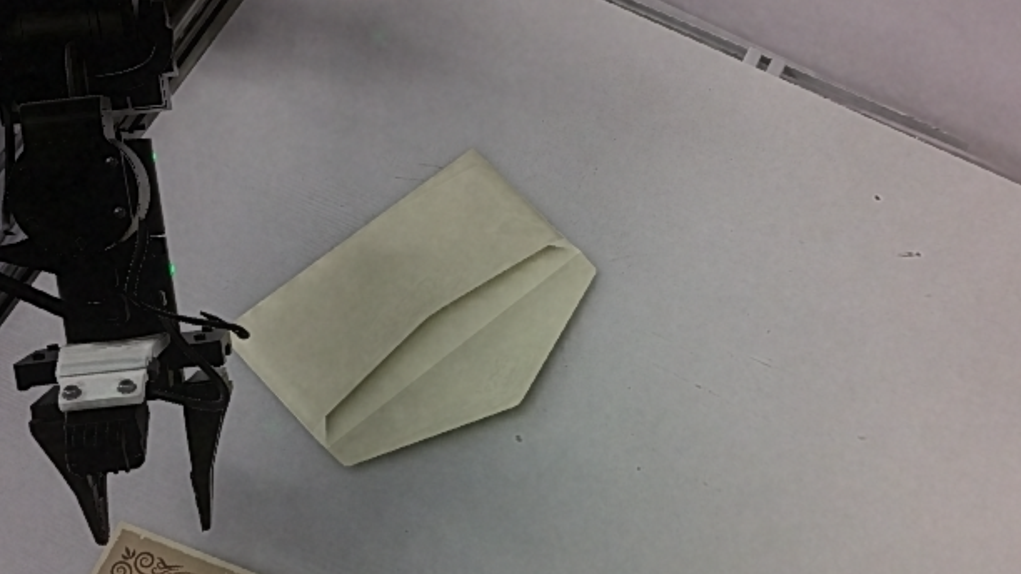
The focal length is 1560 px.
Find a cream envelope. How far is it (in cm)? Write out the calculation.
Position in the image: (427, 302)
Edge pixels: (298, 418), (556, 230)
Apparent size = √((556 - 298)² + (418 - 230)²) = 319 px
Real size ≈ 21.7 cm
Depth = focal length · real size / apparent size = 1560 · 21.7 / 319 = 106.1 cm
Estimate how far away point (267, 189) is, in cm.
106.2
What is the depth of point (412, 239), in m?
1.047
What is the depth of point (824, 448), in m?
1.009
